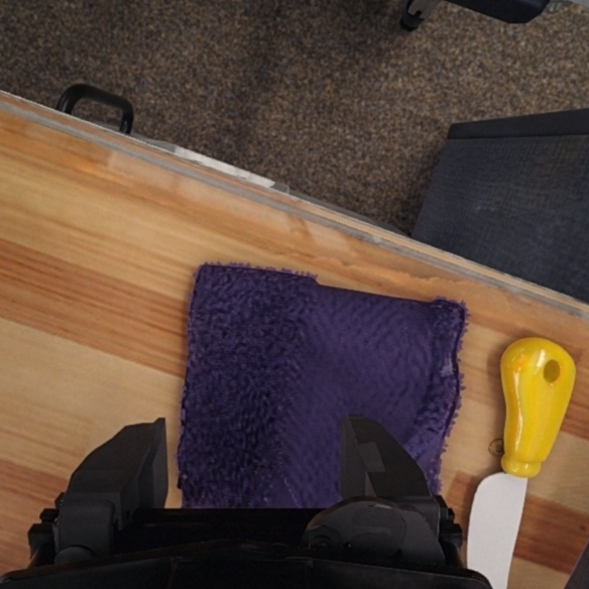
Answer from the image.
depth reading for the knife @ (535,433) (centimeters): 23.3
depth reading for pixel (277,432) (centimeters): 23.6
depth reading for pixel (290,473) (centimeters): 24.5
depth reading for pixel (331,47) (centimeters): 71.3
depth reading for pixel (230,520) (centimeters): 14.4
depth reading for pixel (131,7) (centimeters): 70.3
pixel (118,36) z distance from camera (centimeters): 71.0
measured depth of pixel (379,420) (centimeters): 24.0
